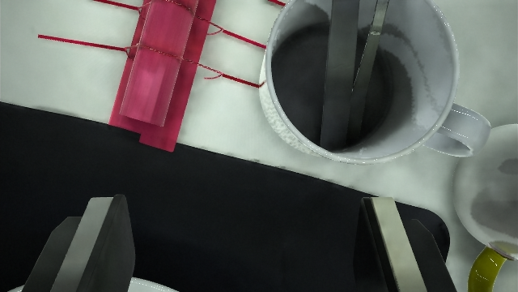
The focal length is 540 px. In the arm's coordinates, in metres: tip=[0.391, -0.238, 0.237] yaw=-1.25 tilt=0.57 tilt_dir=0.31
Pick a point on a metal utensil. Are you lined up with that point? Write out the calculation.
Metal utensil: pixel (347, 10)
Going straight down, the gripper lands at: (250, 171)
Offset right in the picture ≈ 0.045 m
Offset up in the picture ≈ 0.079 m
Picture right, in the arm's axes = (cos(yaw), sin(yaw)) = (cos(-1.25), sin(-1.25)) = (0.315, -0.949)
Picture up, in the arm's axes = (-sin(yaw), cos(yaw)) = (0.949, 0.315)
Move = offset right · picture right + offset up · picture up = 0.045 · (0.315, -0.949) + 0.079 · (0.949, 0.315) = (0.089, -0.018) m
Goal = tip + move = (0.391, -0.238) + (0.089, -0.018) = (0.480, -0.256) m
Length of the move = √(0.089² + (-0.018)²) = 0.091 m
Lined up (within 0.02 m)? 0.091 ≥ 0.02, so no
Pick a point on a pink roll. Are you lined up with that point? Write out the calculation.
Pink roll: pixel (168, 88)
Going straight down, the gripper lands at: (250, 171)
Offset right in the picture ≈ -0.049 m
Offset up in the picture ≈ 0.050 m
Picture right, in the arm's axes = (cos(yaw), sin(yaw)) = (cos(-1.25), sin(-1.25)) = (0.315, -0.949)
Picture up, in the arm's axes = (-sin(yaw), cos(yaw)) = (0.949, 0.315)
Move = offset right · picture right + offset up · picture up = -0.049 · (0.315, -0.949) + 0.050 · (0.949, 0.315) = (0.032, 0.062) m
Goal = tip + move = (0.391, -0.238) + (0.032, 0.062) = (0.423, -0.176) m
Length of the move = √(0.032² + 0.062²) = 0.070 m
Lined up (within 0.02 m)? 0.070 ≥ 0.02, so no
